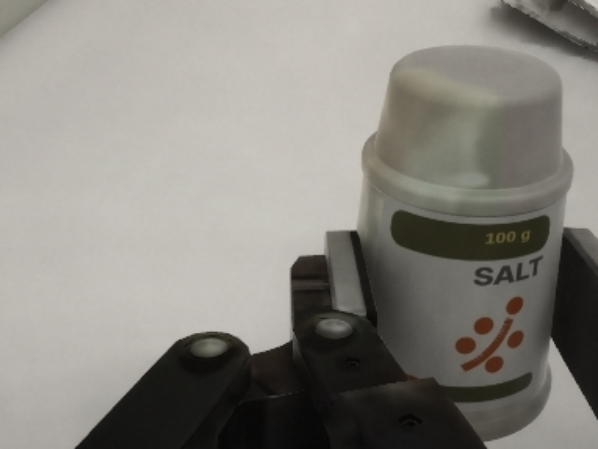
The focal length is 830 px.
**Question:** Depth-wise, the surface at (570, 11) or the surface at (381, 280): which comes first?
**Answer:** the surface at (381, 280)

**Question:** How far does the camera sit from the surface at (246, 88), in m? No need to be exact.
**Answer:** 0.36m

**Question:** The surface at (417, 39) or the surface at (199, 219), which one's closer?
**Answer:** the surface at (199, 219)

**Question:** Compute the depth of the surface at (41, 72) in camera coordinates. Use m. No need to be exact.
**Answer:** 0.37m

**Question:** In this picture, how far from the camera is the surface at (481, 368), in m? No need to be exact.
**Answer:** 0.15m

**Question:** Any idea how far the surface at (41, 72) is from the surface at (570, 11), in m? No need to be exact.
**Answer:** 0.25m

